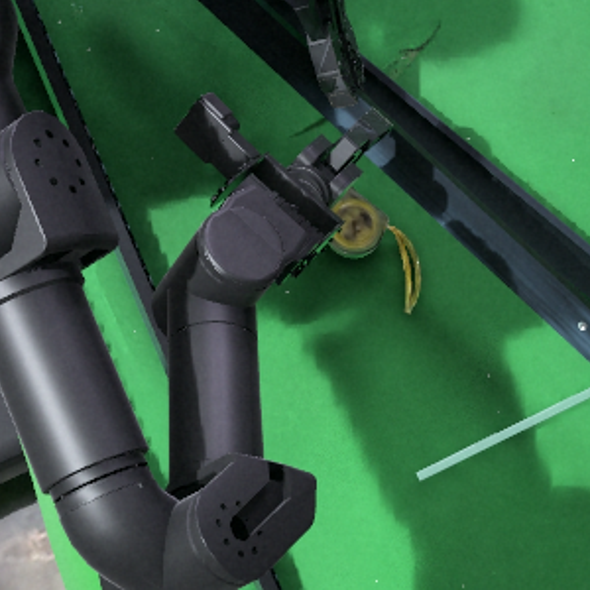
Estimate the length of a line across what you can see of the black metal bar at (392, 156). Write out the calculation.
True size ≈ 4.5 cm
Edges: (381, 168), (410, 137)
Size in pixels = √((410 − 381)² + (168 − 137)²) = 42 px
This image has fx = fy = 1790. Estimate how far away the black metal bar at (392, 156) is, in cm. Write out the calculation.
Depth = focal length × true size / size in pixels = 1790 × 4.5 / 42 = 191.8 cm
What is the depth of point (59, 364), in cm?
129.7
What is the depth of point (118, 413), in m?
1.306
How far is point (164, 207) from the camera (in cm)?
182.4
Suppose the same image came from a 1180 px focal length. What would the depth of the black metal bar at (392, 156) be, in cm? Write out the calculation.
Depth = focal length × true size / size in pixels = 1180 × 4.5 / 42 = 126.4 cm
